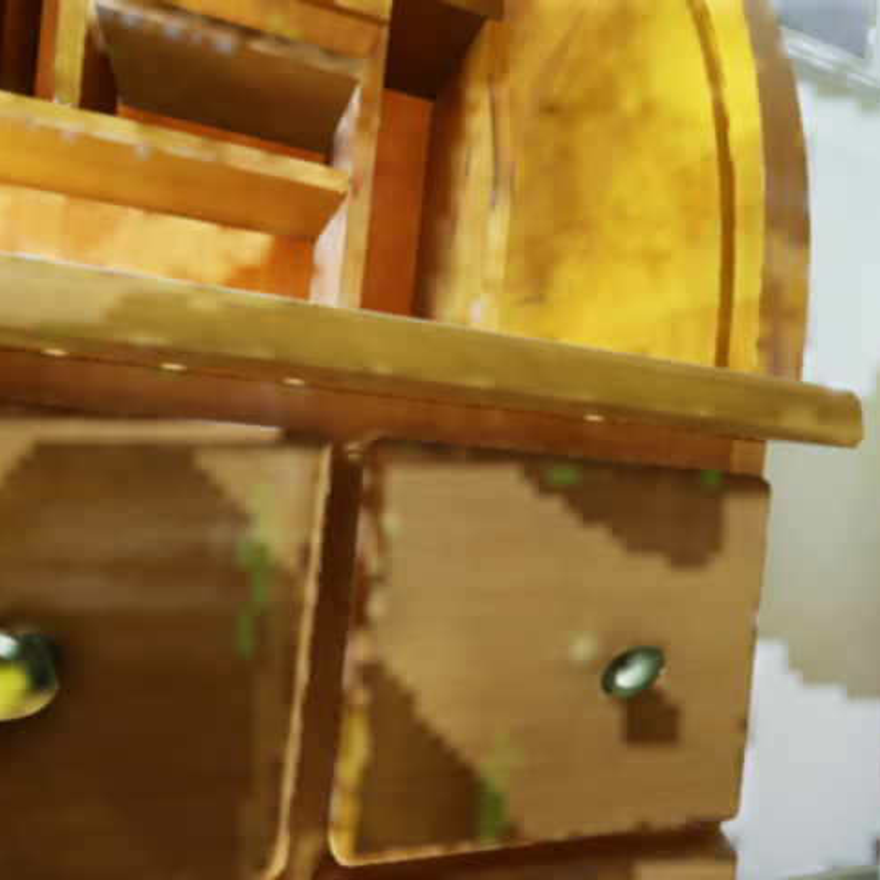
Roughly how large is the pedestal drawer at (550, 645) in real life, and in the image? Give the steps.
True size ≈ 14.0 cm
Opposite edges: (531, 844), (569, 456)
Apparent size = √((569 - 531)² + (844 - 456)²) = 390 px
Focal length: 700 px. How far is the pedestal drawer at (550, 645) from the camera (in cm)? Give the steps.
Depth = focal length × true size / apparent size = 700 × 14.0 / 390 = 25.1 cm
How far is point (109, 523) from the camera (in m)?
0.200
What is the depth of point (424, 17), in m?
0.614
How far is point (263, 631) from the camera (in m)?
0.215
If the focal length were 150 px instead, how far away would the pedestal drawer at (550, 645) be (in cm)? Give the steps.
Depth = focal length × true size / apparent size = 150 × 14.0 / 390 = 5.4 cm
